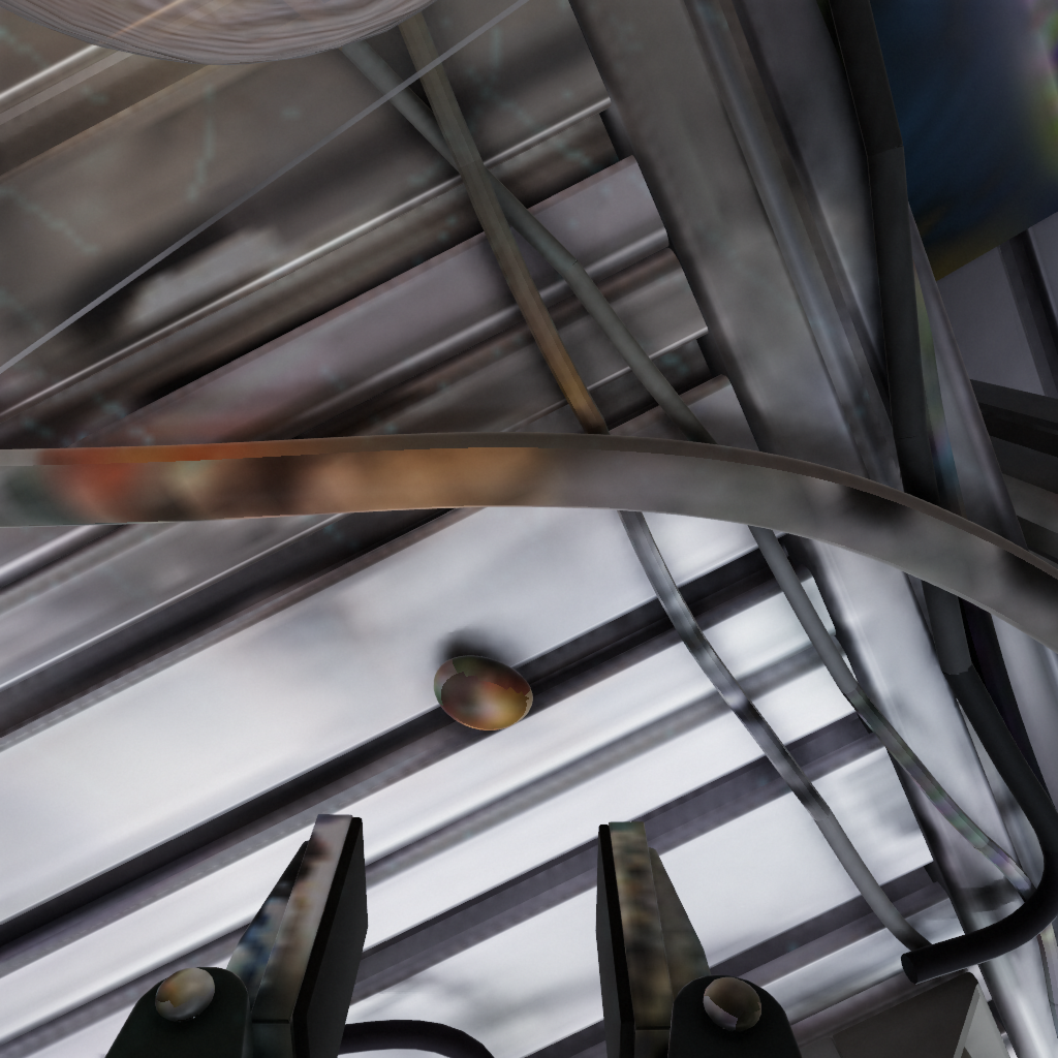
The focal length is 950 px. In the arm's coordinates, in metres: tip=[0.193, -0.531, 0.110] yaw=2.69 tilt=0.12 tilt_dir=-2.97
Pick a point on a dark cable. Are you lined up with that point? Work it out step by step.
Dark cable: pixel (377, 1040)
Spot straight below the gripper: (471, 741)
Error right in the image ≈ -0.020 m
Error up in the image ≈ -0.057 m
Image right, in the arm's axes = (cos(yaw), sin(yaw)) = (cos(2.69), sin(2.69)) = (-0.900, 0.436)
Image up, in the arm's axes = (-sin(yaw), cos(yaw)) = (-0.436, -0.900)
Move = error right × image right + error up × image up = -0.020 × (-0.900, 0.436) + (-0.057) × (-0.436, -0.900) = (0.043, 0.043) m
New position = tip + move = (0.193, -0.531) + (0.043, 0.043) = (0.236, -0.488) m
Length of the move = √(0.043² + 0.043²) = 0.061 m
Lined up (within 0.02 m)? 0.061 ≥ 0.02, so no
